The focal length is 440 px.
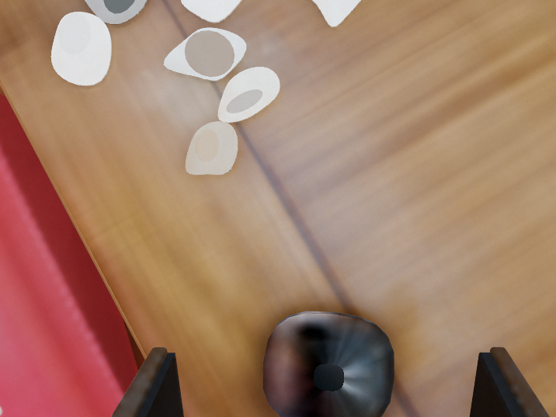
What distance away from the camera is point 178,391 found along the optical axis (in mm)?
126

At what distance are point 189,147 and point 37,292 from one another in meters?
0.183

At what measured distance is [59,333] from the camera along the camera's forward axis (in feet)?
0.983

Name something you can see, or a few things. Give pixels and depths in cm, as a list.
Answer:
- glossy black container (327, 359): 16.2 cm

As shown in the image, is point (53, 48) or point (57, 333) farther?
point (57, 333)

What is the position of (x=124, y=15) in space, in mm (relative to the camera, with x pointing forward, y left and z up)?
(199, 67, 87)

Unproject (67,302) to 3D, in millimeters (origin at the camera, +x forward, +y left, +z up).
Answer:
(299, 131, -59)

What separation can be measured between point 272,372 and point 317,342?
0.066 feet

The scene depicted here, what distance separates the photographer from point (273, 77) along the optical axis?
0.625ft

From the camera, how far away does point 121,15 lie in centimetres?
19.9

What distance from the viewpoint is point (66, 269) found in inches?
12.35

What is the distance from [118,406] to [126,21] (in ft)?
0.531

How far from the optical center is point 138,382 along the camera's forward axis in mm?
112

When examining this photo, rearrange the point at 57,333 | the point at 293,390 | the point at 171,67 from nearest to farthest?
the point at 293,390
the point at 171,67
the point at 57,333

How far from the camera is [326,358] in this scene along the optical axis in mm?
162

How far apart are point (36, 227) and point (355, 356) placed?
0.244 metres

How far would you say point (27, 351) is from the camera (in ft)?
1.018

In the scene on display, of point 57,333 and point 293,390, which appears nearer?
point 293,390
